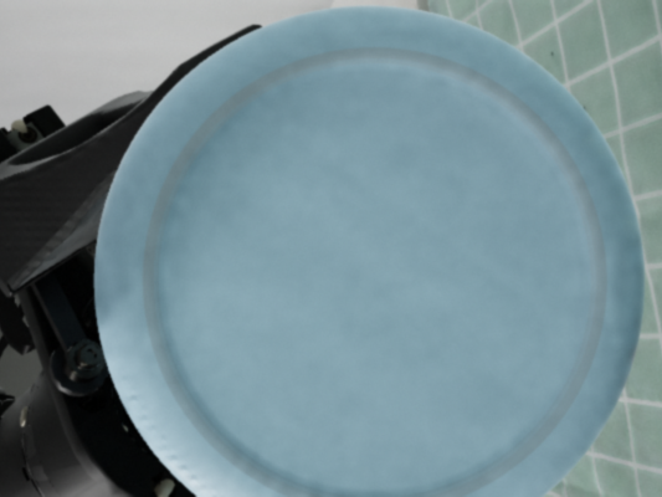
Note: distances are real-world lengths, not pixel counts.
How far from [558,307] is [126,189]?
0.044 m

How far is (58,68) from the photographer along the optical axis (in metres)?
1.146

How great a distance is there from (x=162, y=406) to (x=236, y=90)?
0.103 ft

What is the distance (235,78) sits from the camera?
0.296 feet

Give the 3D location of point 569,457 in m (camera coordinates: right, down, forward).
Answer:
(0.024, 0.021, 0.092)

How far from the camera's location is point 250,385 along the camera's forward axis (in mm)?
90

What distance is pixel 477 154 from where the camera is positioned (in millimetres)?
92

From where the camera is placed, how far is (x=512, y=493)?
3.56 inches

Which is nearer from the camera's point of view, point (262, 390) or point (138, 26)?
point (262, 390)

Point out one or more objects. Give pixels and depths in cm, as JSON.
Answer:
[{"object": "light blue cup", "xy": [400, 160], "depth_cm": 9.2}]

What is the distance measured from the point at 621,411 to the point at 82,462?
433 mm

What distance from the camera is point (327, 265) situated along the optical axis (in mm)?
91

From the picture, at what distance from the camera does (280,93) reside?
0.091 meters

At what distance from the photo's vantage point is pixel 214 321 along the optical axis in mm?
90

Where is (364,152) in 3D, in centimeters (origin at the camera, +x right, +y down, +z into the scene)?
(0.3, -1.0, 9.1)

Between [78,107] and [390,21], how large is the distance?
1373mm

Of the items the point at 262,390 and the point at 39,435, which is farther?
the point at 39,435

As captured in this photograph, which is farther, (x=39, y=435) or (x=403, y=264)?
(x=39, y=435)
